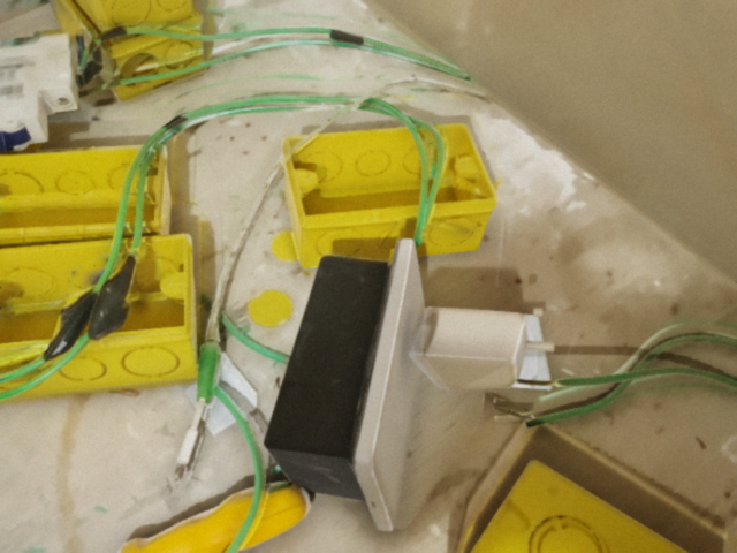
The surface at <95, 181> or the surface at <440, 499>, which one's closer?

the surface at <440, 499>

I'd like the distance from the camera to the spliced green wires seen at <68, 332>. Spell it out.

thirty-six centimetres

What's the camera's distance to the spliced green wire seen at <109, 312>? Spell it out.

thirty-five centimetres

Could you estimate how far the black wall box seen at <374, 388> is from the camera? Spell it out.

thirty-two centimetres

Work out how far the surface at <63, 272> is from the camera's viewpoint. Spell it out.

forty centimetres

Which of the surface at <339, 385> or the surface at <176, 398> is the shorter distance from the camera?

the surface at <339, 385>

